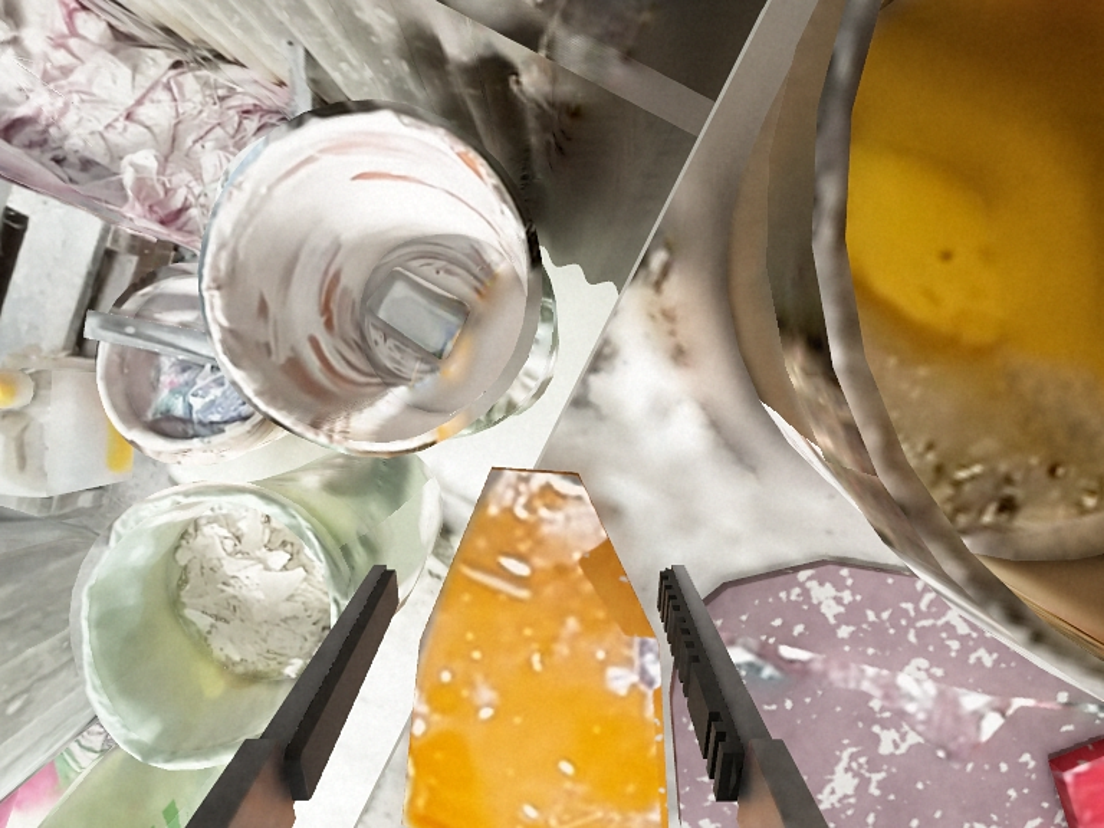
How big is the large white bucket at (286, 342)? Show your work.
True span ≈ 27.5 cm
Edges: (282, 428), (462, 129)
Span in pixels = √((462 − 282)² + (428 − 129)²) = 349 px
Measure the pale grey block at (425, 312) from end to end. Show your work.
True span ≈ 11.0 cm
Edges: (381, 283), (458, 334)
Span in pixels = √((458 − 381)² + (334 − 283)²) = 92 px
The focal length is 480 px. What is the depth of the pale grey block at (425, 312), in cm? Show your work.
Depth = focal length × true span / span in pixels = 480 × 11.0 / 92 = 57.4 cm
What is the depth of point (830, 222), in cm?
7.1
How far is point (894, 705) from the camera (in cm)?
15.5
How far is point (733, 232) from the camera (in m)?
0.131
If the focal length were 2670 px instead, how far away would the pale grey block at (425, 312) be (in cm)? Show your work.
Depth = focal length × true span / span in pixels = 2670 × 11.0 / 92 = 319.2 cm
